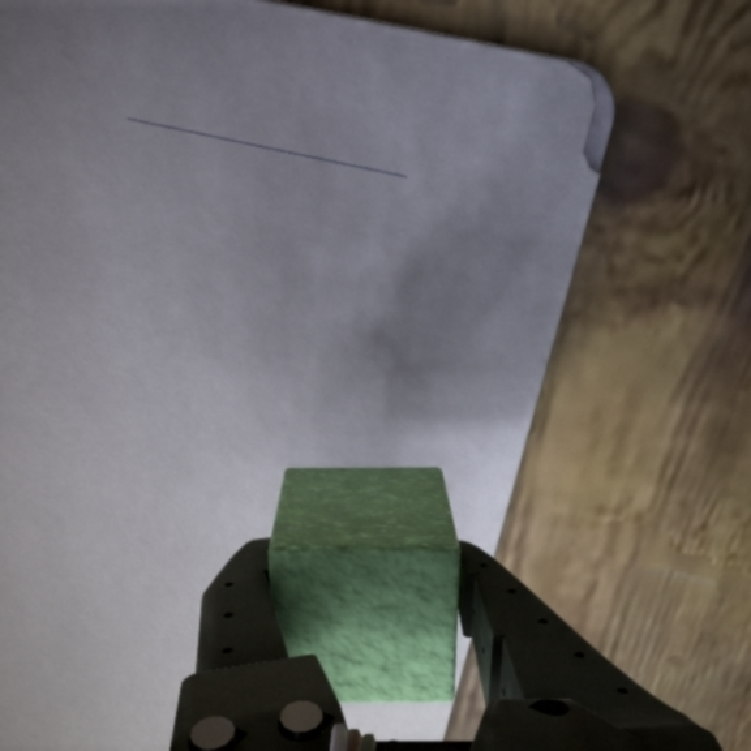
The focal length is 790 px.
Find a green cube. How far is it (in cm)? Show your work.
Pixel: (373, 599)
Edges: (364, 468), (364, 702)
Apparent span = 702 - 468 = 234 px
Physical span ≈ 4.5 cm
Distance from the camera = focal length * physical span / apparent span = 790 * 4.5 / 234 = 15.2 cm
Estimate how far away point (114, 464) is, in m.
0.215
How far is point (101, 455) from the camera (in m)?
0.215
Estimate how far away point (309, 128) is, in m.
0.186
